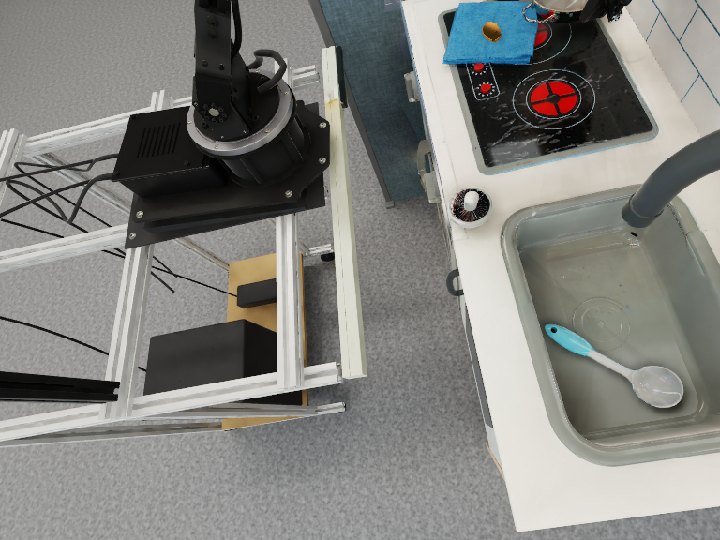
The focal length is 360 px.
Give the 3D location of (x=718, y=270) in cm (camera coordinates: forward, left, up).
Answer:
(28.7, -32.4, 0.0)

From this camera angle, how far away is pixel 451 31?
47.6 centimetres

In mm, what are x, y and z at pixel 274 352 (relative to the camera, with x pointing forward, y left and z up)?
(835, 180, -183)

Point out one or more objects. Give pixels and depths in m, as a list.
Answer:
- utensil [667,387]: 0.316 m
- blue cloth [514,33]: 0.442 m

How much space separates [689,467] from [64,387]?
1.771 feet

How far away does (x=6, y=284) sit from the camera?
58.30 inches

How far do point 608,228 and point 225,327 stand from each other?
677mm

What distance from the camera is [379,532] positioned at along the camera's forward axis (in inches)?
33.49

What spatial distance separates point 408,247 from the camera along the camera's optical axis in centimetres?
109.3

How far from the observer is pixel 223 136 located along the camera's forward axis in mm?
369

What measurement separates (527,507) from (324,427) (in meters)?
0.764

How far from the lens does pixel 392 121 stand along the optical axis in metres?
0.849

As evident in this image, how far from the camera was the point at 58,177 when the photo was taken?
1.633 meters

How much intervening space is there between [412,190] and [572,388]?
84.7cm

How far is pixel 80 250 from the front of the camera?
0.560m

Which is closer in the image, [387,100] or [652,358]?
[652,358]

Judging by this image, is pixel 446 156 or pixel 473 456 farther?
pixel 473 456

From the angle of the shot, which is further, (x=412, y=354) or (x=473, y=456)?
(x=412, y=354)
